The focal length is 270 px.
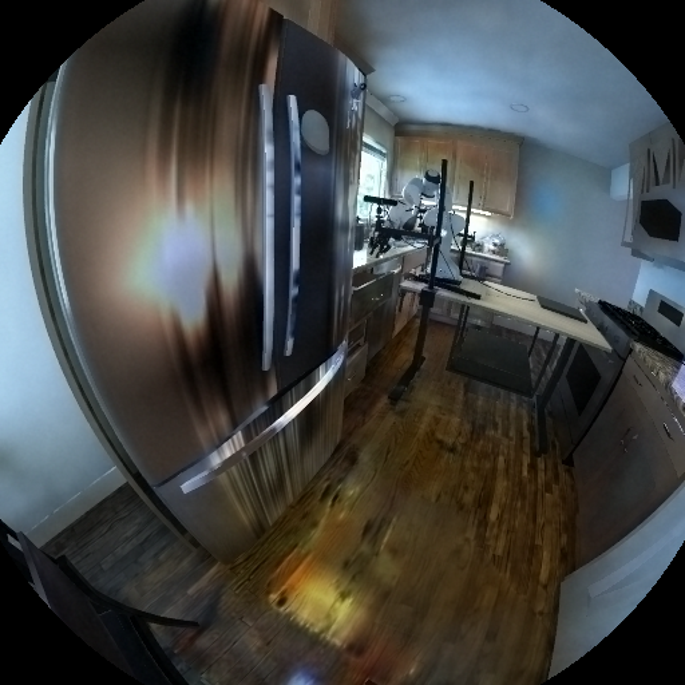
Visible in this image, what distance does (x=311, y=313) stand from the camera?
0.812 meters

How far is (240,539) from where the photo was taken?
759mm

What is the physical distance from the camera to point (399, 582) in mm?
777

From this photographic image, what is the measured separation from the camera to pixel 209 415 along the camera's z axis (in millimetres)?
541

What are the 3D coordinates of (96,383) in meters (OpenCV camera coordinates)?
(-0.399, 0.066, 0.312)

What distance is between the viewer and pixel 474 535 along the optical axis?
941mm

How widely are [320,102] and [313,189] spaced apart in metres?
0.260

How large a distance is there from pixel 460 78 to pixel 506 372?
7.088 feet

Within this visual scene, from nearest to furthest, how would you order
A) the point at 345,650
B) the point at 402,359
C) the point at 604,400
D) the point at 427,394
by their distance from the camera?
the point at 345,650, the point at 604,400, the point at 427,394, the point at 402,359

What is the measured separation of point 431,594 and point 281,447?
0.872 m

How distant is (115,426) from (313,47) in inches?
38.72

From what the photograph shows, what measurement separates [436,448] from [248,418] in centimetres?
118.6

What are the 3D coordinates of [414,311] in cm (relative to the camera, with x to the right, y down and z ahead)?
(78.8, -34.6, 291.7)

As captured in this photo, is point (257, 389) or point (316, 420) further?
point (316, 420)

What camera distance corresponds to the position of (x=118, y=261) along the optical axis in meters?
0.296

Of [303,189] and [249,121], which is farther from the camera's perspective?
[303,189]

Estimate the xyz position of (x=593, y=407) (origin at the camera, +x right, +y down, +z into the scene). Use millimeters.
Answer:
(1434, 371, 1057)

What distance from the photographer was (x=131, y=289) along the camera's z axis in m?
0.329

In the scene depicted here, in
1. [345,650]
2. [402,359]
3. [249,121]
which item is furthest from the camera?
[402,359]

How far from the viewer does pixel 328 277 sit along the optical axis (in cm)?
83.0

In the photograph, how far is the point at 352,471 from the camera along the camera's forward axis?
1.306m

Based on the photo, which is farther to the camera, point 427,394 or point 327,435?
point 427,394

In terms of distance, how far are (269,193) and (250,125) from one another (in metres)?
0.162
